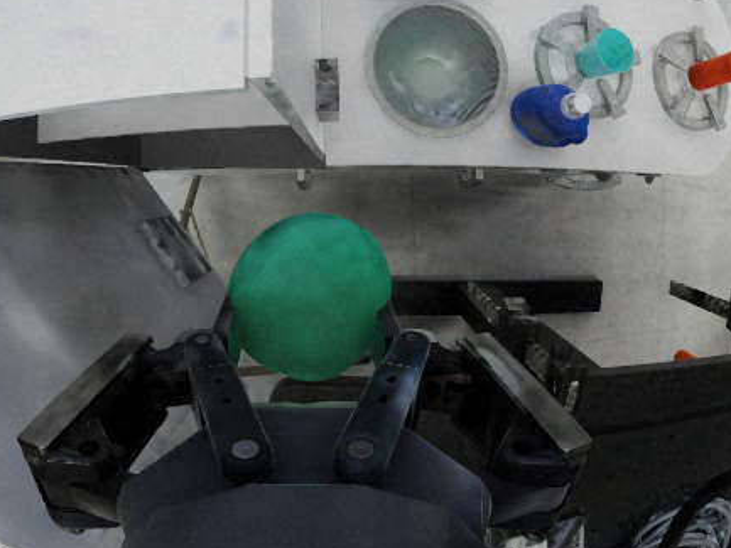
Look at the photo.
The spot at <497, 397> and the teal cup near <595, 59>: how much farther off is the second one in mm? About 314mm.
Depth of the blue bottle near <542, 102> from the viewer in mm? About 436mm.
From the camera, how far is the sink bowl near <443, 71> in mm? About 570mm.
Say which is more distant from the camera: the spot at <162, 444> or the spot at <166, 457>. The spot at <162, 444>.
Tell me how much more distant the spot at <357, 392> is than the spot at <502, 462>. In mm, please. About 193mm.
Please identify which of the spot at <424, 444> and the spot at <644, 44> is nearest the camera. The spot at <424, 444>.
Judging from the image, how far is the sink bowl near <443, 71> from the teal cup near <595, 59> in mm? About 193mm.
